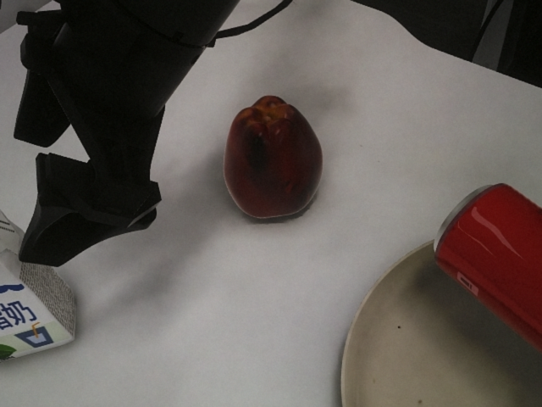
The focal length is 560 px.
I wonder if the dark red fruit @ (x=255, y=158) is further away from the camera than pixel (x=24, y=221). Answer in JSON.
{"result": false}

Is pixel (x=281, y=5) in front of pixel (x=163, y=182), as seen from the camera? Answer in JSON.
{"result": true}

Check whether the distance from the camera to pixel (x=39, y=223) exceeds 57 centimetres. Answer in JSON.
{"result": false}

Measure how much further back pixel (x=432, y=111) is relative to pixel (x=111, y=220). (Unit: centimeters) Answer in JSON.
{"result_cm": 23.7}

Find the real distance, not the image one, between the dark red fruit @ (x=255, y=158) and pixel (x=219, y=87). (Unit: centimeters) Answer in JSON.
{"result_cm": 17.4}

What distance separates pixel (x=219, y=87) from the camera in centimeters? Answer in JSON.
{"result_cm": 52.7}

